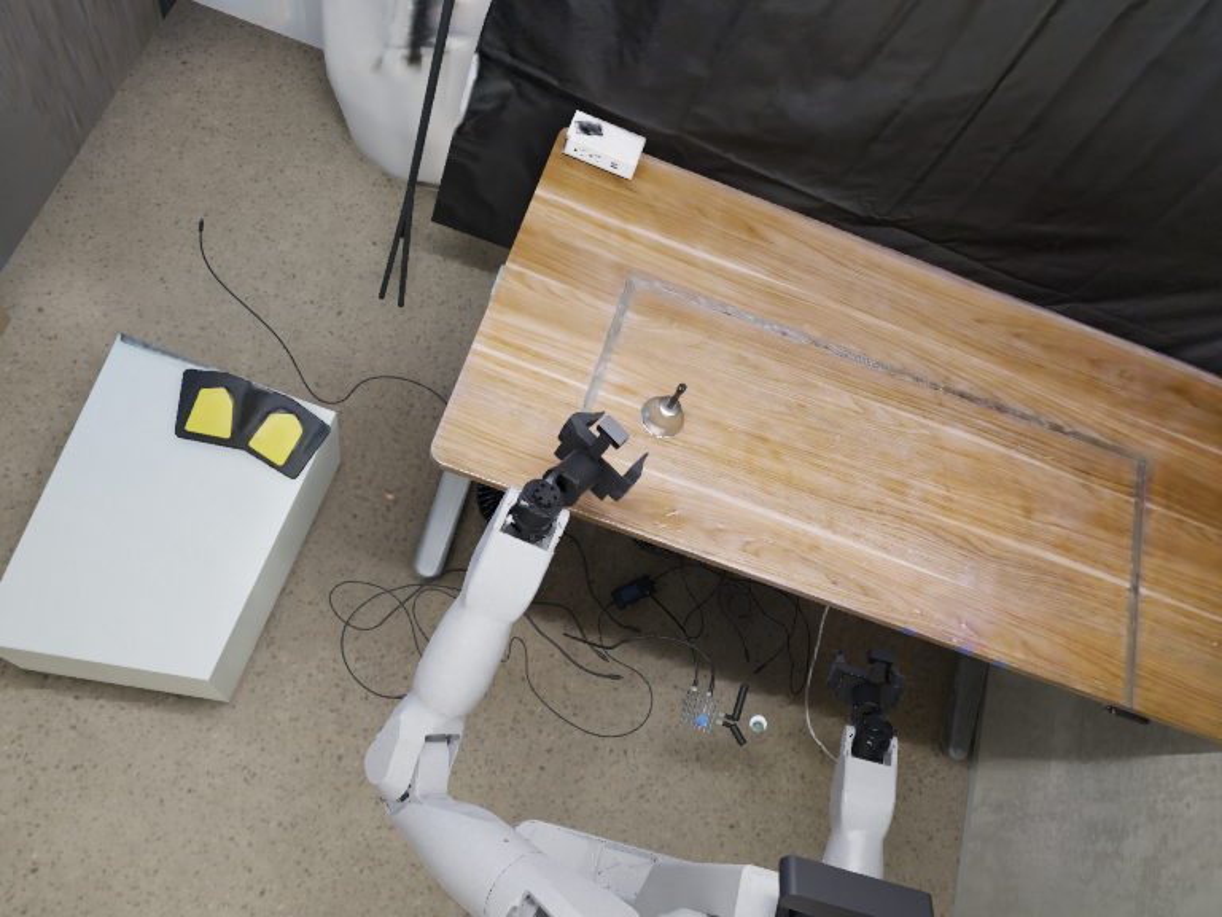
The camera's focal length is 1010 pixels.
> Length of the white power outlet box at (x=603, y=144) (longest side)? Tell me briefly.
Somewhere around 0.14 meters.
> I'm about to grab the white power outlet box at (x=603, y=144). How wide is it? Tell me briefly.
Best guess: 0.08 meters.
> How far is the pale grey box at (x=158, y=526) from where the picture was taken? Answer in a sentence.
The camera is 2.03 meters from the pale grey box at (x=158, y=526).
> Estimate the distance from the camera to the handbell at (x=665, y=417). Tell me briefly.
1.69 meters or so.
